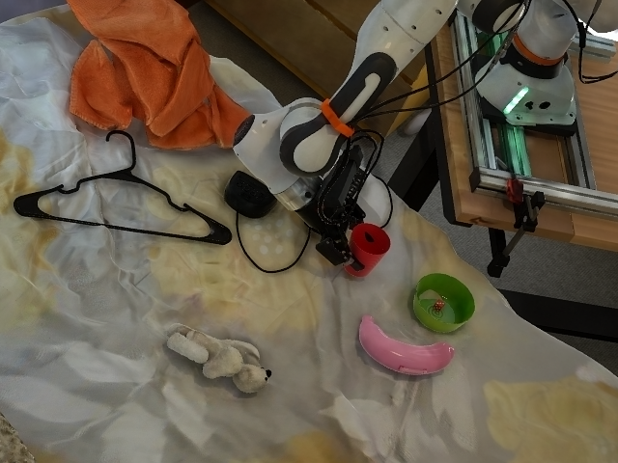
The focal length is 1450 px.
**If I'm looking through this camera, how far away is the green bowl @ (458,299)?**
2.81 m from the camera.

**The surface at (147,122) is how far from the camera?**
I'd say 2.75 m.

**How far off is the orange towel @ (167,46) from whoever took this picture?**
Close to 2.78 m.

**The red cup @ (366,253) is how far from the orange towel @ (167,46)?**
Best guess: 0.55 m.

**the depth at the black clothes hanger @ (25,208)?**
That's 2.57 m.

